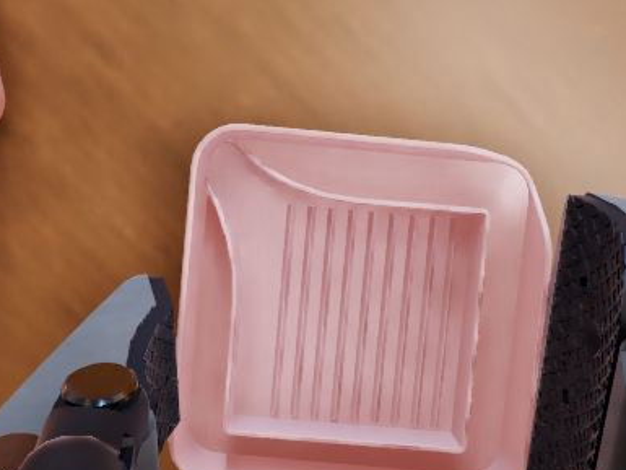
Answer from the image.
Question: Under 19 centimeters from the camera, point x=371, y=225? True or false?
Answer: true

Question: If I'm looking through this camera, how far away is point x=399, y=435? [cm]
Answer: approx. 13.4 centimeters

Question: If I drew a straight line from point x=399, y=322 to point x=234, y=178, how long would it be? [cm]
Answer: approx. 3.9 centimeters

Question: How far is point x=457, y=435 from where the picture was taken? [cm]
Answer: approx. 13.4 centimeters

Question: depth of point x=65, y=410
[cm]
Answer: approx. 7.5 centimeters

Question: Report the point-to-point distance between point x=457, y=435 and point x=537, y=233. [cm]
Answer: approx. 3.8 centimeters

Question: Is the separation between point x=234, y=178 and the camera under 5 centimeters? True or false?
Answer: false

